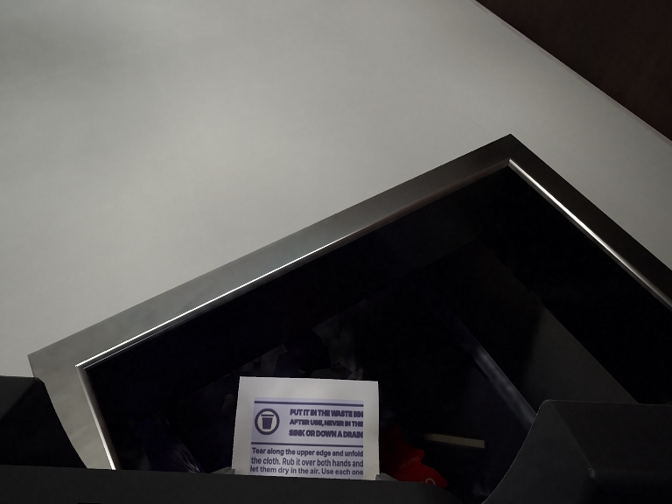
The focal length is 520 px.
distance from point <658, 32> to the stirrer near <455, 441>? Roughly is fine. Reply in plain English.
Answer: Estimated: 0.35 m.
From this vantage point, how far off is point <595, 249>? Roughly is fine. Reply in plain English.
Answer: Depth: 0.28 m.
the stirrer near <455, 441> or point <565, 241> nearer to camera
Reply in plain English.
Answer: Point <565, 241>, by the look of it.
Say the depth of point <420, 164>. Roughly is fine. Reply in plain English.
Answer: Roughly 0.31 m.
What's the distance between point <397, 61> and point <595, 249>? Roughly is fine. Reply in plain English.
Answer: It comes to 0.19 m.
Point <495, 29> or point <658, 32>, farther from camera? Reply in plain English.
Answer: Point <495, 29>, by depth.
For this image, is point <397, 61> less than 0.6 m away from the camera?
Answer: Yep
